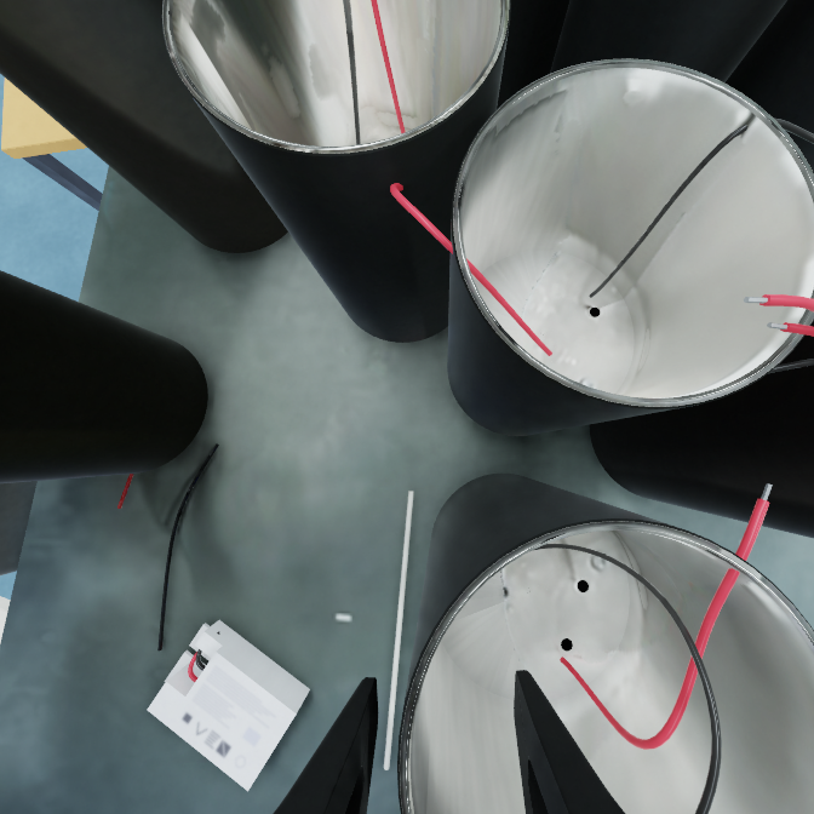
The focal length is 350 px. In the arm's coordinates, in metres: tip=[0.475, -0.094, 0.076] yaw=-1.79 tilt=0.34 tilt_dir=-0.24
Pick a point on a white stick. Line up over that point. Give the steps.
White stick: pixel (410, 514)
Spot straight below the gripper: (445, 586)
Error right in the picture ≈ -0.023 m
Error up in the picture ≈ 0.020 m
Picture right, in the arm's axes = (cos(yaw), sin(yaw)) = (cos(-1.79), sin(-1.79)) = (-0.217, -0.976)
Picture up, in the arm's axes = (-sin(yaw), cos(yaw)) = (0.976, -0.217)
Move = error right × picture right + error up × picture up = -0.023 × (-0.217, -0.976) + 0.020 × (0.976, -0.217) = (0.025, 0.018) m
New position = tip + move = (0.475, -0.094) + (0.025, 0.018) = (0.500, -0.076) m
Length of the move = √(0.025² + 0.018²) = 0.031 m
Lined up before moving (within 0.02 m)? 0.031 ≥ 0.02, so no
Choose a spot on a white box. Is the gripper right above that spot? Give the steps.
White box: pixel (246, 726)
Spot straight below the gripper: (445, 586)
Error right in the picture ≈ -0.109 m
Error up in the picture ≈ -0.091 m
Picture right, in the arm's axes = (cos(yaw), sin(yaw)) = (cos(-1.79), sin(-1.79)) = (-0.217, -0.976)
Picture up, in the arm's axes = (-sin(yaw), cos(yaw)) = (0.976, -0.217)
Move = error right × picture right + error up × picture up = -0.109 × (-0.217, -0.976) + (-0.091) × (0.976, -0.217) = (-0.065, 0.126) m
New position = tip + move = (0.475, -0.094) + (-0.065, 0.126) = (0.410, 0.032) m
Length of the move = √((-0.065)² + 0.126²) = 0.142 m
Lined up (within 0.02 m)? 0.142 ≥ 0.02, so no
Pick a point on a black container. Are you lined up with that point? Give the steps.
Black container: pixel (612, 268)
Spot straight below the gripper: (445, 586)
Error right in the picture ≈ 0.081 m
Error up in the picture ≈ 0.148 m
Picture right, in the arm's axes = (cos(yaw), sin(yaw)) = (cos(-1.79), sin(-1.79)) = (-0.217, -0.976)
Picture up, in the arm's axes = (-sin(yaw), cos(yaw)) = (0.976, -0.217)
Move = error right × picture right + error up × picture up = 0.081 × (-0.217, -0.976) + 0.148 × (0.976, -0.217) = (0.127, -0.111) m
New position = tip + move = (0.475, -0.094) + (0.127, -0.111) = (0.602, -0.205) m
Length of the move = √(0.127² + (-0.111)²) = 0.169 m
Lined up (within 0.02 m)? 0.169 ≥ 0.02, so no
